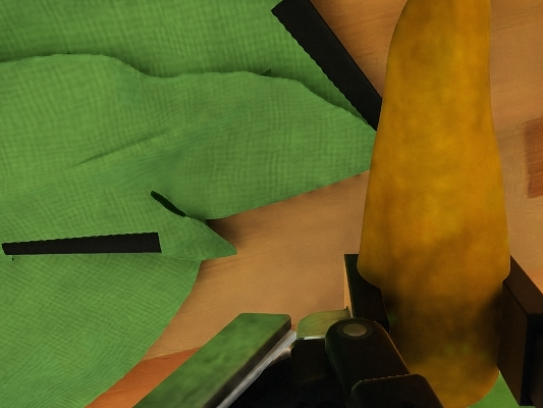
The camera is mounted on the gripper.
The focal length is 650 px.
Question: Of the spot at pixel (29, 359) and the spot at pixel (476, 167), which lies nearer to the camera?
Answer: spot at pixel (476, 167)

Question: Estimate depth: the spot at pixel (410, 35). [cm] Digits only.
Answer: 12.8

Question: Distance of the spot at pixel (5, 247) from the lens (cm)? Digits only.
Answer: 20.2

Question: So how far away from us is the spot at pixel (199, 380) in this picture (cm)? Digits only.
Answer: 10.2

